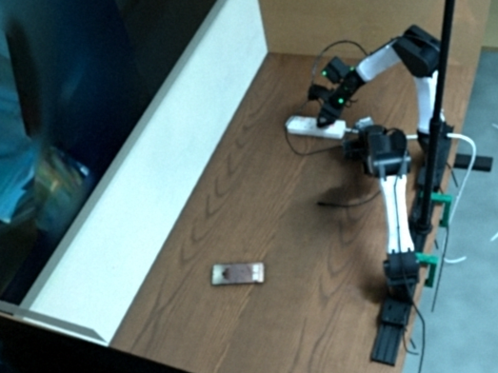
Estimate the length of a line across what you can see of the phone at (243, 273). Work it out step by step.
Actual span ≈ 16.1 cm
Edges: (212, 275), (264, 272)
Apparent span = √((264 - 212)² + (275 - 272)²) = 52 px
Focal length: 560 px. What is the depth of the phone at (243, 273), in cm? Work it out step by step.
Distance from the camera = focal length · actual span / apparent span = 560 · 16.1 / 52 = 173.4 cm
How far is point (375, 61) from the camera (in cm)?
163.4
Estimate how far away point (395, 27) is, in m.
2.068
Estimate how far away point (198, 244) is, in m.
1.834
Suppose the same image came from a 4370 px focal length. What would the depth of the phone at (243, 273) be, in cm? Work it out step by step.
Distance from the camera = focal length · actual span / apparent span = 4370 · 16.1 / 52 = 1353.0 cm
